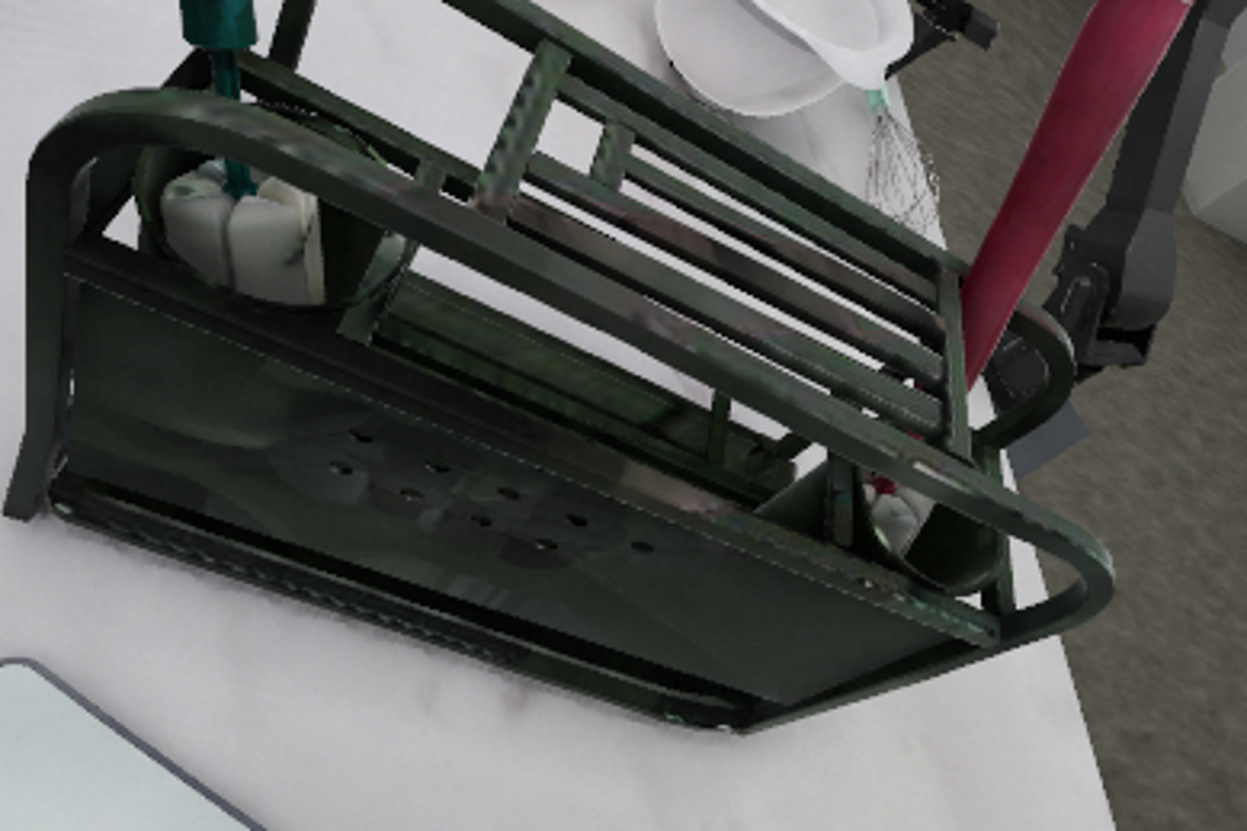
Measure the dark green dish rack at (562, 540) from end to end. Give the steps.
Physical size: about 35.0 cm
Edge pixels: (29, 163), (1002, 467)
Size in pixels = sqrt((1002 - 29)^2 + (467 - 163)^2) = 1019 px
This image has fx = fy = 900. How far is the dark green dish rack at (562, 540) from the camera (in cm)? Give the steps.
Depth = focal length * physical size / size in pixels = 900 * 35.0 / 1019 = 30.9 cm
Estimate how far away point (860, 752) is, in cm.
50.2
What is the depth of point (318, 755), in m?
0.367
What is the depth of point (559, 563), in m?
0.348
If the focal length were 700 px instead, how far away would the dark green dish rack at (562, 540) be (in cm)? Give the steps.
Depth = focal length * physical size / size in pixels = 700 * 35.0 / 1019 = 24.0 cm
